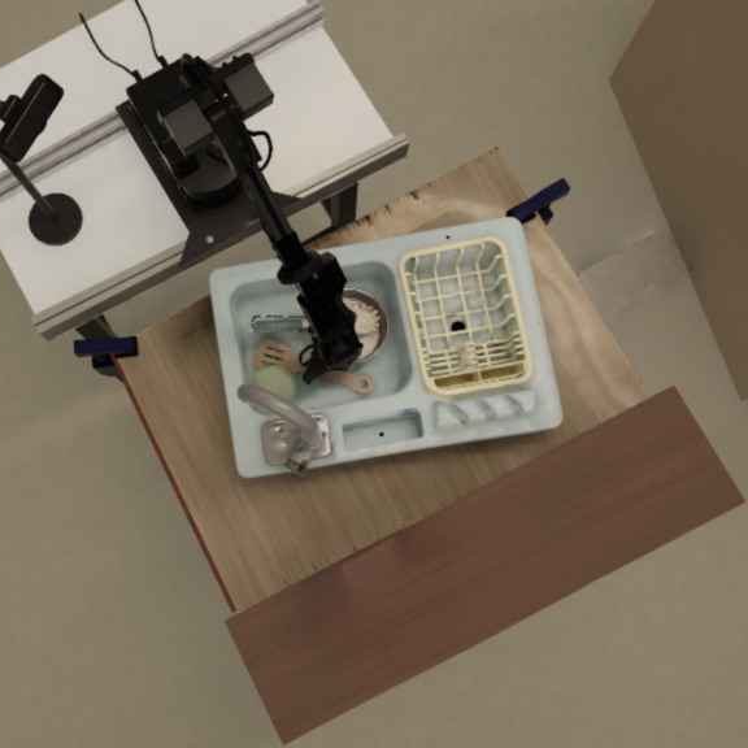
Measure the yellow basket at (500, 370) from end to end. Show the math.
Actual size ≈ 18.7 cm
Edges: (449, 243), (481, 390)
Apparent size = √((481 − 449)² + (390 − 243)²) = 150 px
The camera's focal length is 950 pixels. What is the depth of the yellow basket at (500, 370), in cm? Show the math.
Depth = focal length × actual size / apparent size = 950 × 18.7 / 150 = 118.4 cm
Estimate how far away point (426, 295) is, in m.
1.219
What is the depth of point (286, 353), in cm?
121.6
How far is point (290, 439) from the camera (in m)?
1.135
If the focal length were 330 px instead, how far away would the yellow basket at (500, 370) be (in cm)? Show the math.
Depth = focal length × actual size / apparent size = 330 × 18.7 / 150 = 41.1 cm
